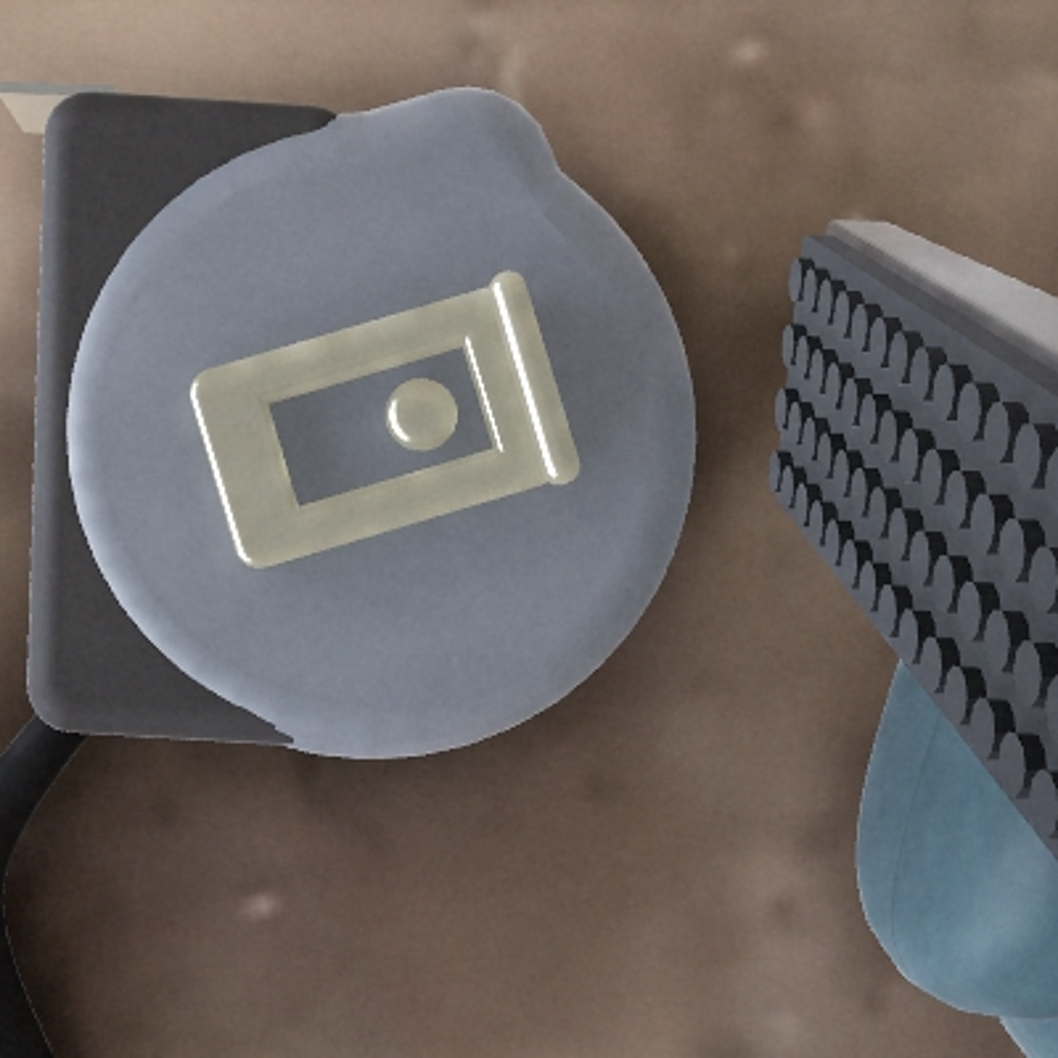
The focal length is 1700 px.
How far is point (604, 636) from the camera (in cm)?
14.3
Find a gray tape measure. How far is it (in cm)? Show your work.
Pixel: (453, 437)
Endpoints: (35, 420), (695, 420)
Span in the image = 695 - 35 = 660 px
True span ~ 5.6 cm
Distance = focal length * true span / span in the image = 1700 * 5.6 / 660 = 14.4 cm
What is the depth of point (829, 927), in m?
0.167
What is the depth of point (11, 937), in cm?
16.5
